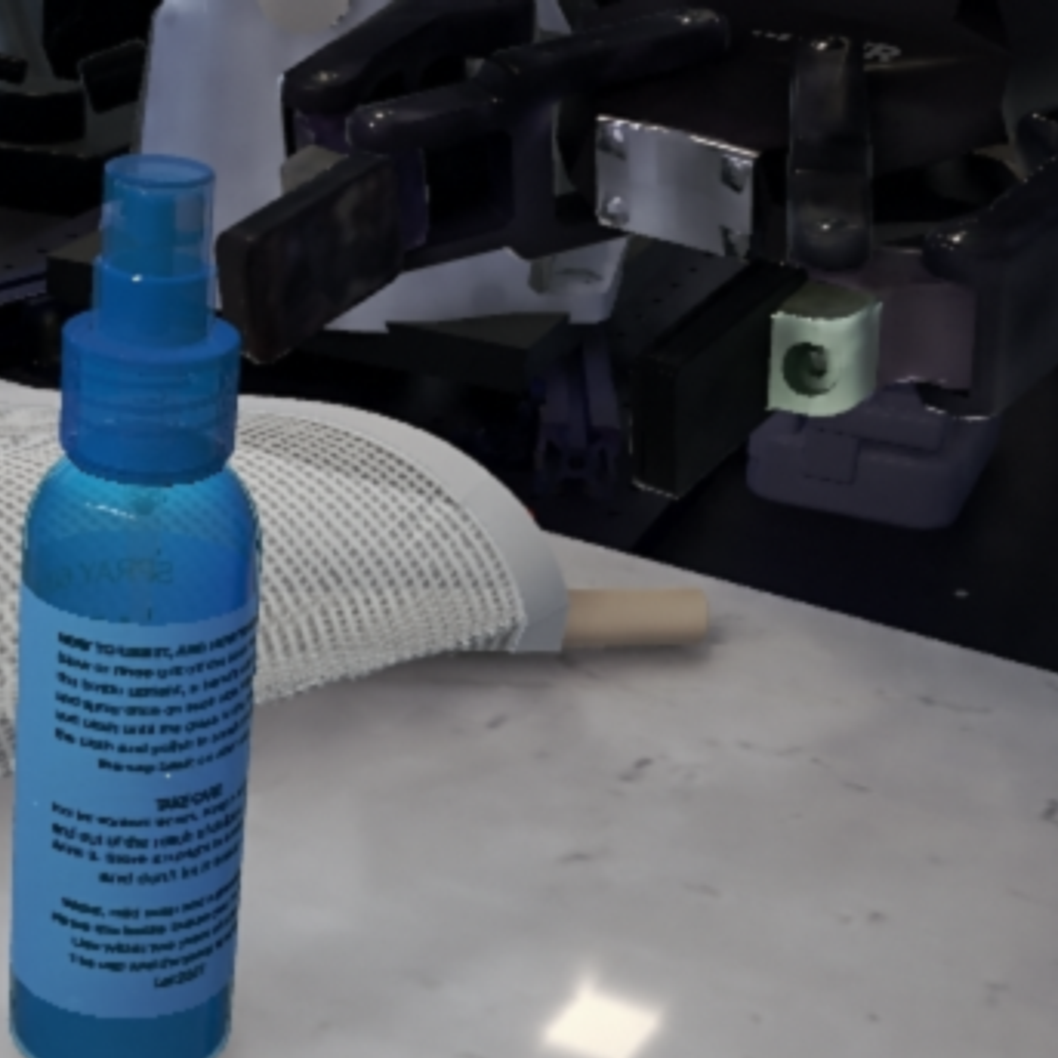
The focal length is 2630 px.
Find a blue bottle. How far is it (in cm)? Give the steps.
Pixel: (94, 957)
Endpoints: (15, 767), (246, 779)
Apparent size = √((246 - 15)² + (779 - 767)²) = 231 px
Real size ≈ 3.0 cm
Depth = focal length × real size / apparent size = 2630 × 3.0 / 231 = 34.2 cm
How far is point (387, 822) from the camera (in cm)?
43.5
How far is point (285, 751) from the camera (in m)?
0.456
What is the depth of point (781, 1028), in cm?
38.7
